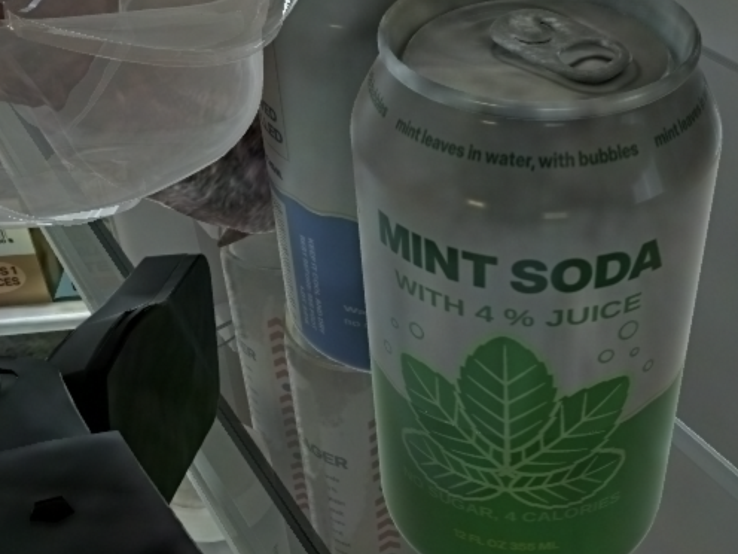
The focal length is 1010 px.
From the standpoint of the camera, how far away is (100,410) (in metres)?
0.092

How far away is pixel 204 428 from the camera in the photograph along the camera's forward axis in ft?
0.403

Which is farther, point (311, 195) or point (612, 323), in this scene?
point (311, 195)

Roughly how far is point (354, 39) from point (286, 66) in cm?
2.0

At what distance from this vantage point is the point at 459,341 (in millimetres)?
172

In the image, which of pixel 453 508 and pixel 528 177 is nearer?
pixel 528 177

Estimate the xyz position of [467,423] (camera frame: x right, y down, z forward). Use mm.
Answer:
(18, 27, 184)

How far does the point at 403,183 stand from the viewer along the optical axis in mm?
160

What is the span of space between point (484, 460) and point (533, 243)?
5.2 centimetres

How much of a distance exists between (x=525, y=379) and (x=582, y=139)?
45 mm

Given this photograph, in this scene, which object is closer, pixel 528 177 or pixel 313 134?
pixel 528 177

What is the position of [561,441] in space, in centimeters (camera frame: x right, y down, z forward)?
(3.5, 3.0, 18.2)

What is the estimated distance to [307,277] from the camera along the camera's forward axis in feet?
0.853

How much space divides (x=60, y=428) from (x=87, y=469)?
0.61 inches

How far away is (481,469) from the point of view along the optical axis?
0.625 ft

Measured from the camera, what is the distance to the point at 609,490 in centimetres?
19.5

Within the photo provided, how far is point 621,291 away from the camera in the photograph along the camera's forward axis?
0.533ft

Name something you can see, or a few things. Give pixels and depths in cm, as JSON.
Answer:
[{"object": "soda can", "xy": [575, 259], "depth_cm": 15.6}]
